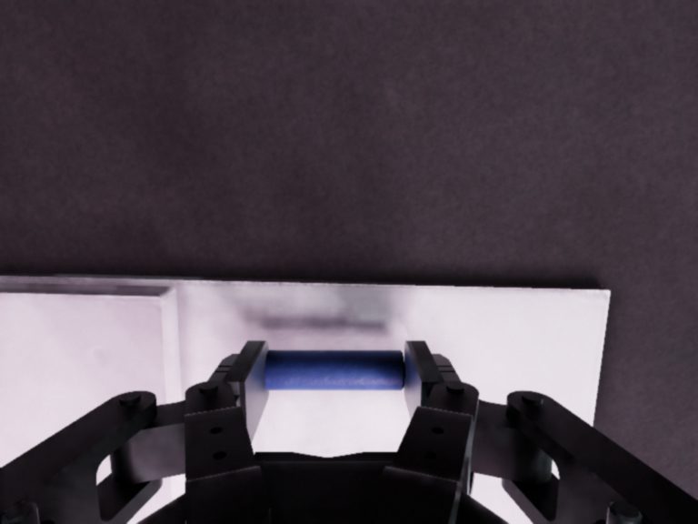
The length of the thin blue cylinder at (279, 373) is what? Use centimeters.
4.9cm
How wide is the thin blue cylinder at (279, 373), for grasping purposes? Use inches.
0.5in
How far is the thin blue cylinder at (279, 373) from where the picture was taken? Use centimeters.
15.9cm
